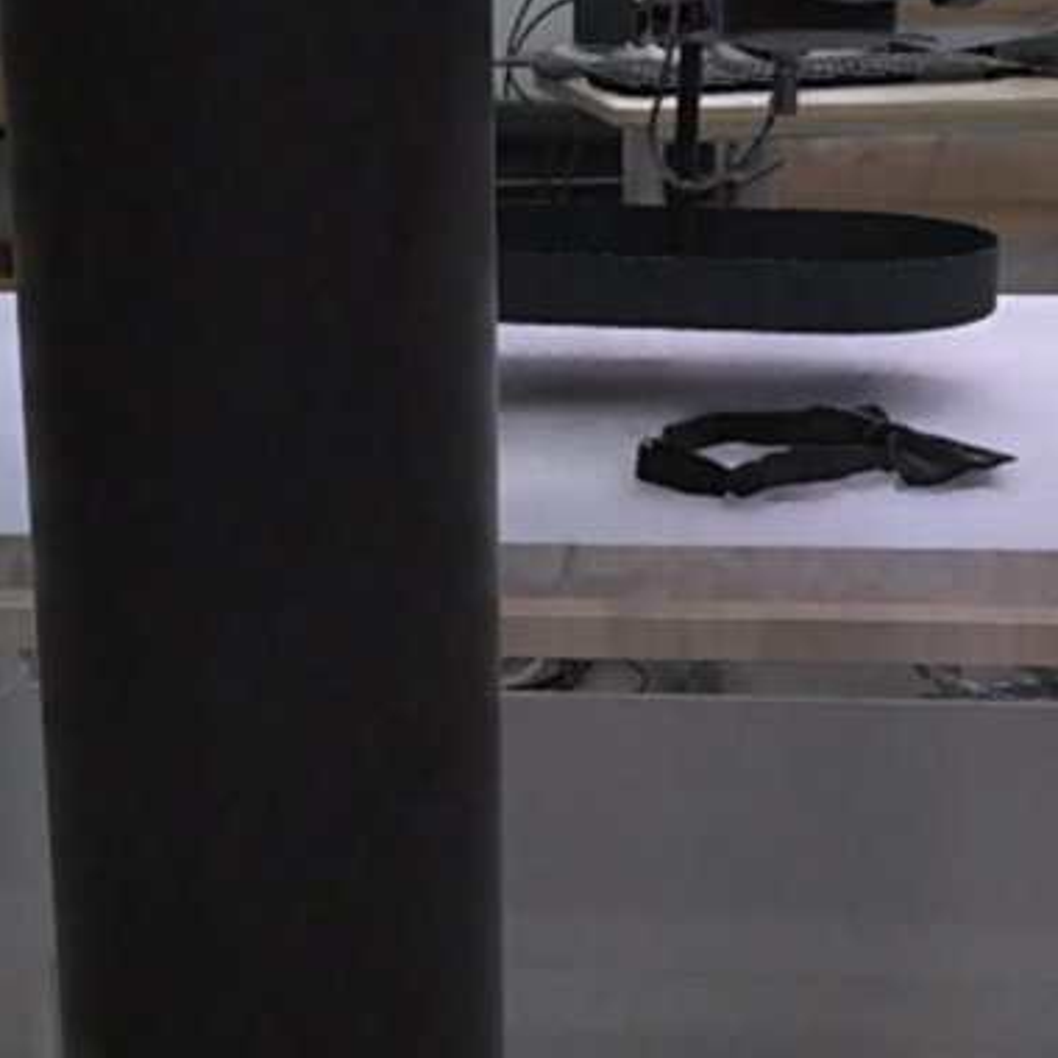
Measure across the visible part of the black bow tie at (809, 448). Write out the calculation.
True span: about 13.0 cm
Opposite edges: (637, 459), (957, 440)
Span in pixels = sqrt((957 - 637)^2 + (459 - 440)^2) = 321 px
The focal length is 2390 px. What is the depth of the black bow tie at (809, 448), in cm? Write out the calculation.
Depth = focal length * true span / span in pixels = 2390 * 13.0 / 321 = 96.8 cm
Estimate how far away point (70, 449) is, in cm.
61.3
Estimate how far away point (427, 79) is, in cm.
59.5
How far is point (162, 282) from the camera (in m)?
0.587
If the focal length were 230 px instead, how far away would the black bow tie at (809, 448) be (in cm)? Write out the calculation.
Depth = focal length * true span / span in pixels = 230 * 13.0 / 321 = 9.3 cm
